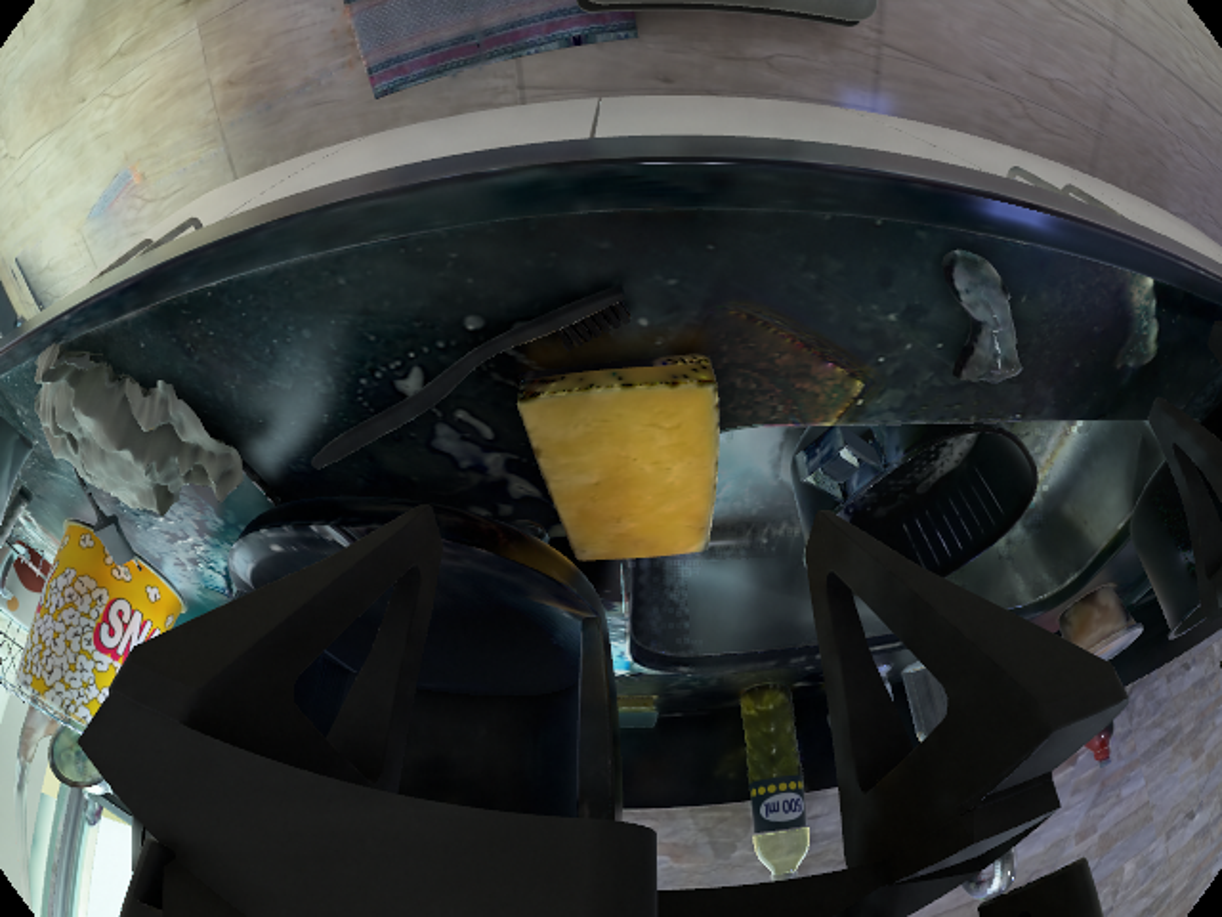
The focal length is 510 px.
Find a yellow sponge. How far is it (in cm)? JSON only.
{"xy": [583, 428], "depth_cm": 19.7}
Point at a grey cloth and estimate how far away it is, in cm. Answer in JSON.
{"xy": [149, 451], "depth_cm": 18.9}
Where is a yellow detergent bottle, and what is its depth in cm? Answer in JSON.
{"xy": [766, 751], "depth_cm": 42.8}
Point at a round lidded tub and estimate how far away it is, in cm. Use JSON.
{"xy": [1108, 612], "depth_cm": 37.2}
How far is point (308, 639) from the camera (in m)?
0.06
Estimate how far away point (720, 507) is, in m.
0.51
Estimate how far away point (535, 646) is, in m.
0.31
